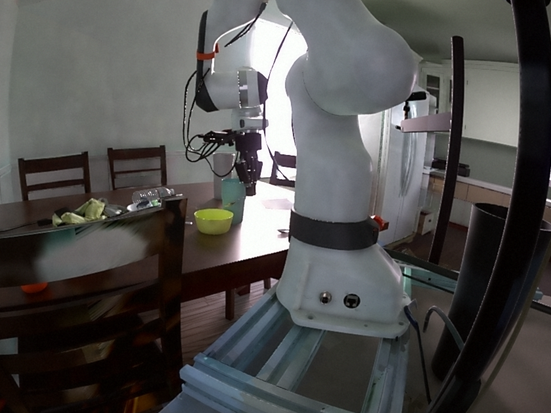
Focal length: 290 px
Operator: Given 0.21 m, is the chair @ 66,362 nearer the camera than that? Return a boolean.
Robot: false
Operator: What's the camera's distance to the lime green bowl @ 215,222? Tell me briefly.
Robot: 0.824 m from the camera.
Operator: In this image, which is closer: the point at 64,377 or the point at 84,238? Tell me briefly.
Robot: It looks like the point at 84,238 is nearer.
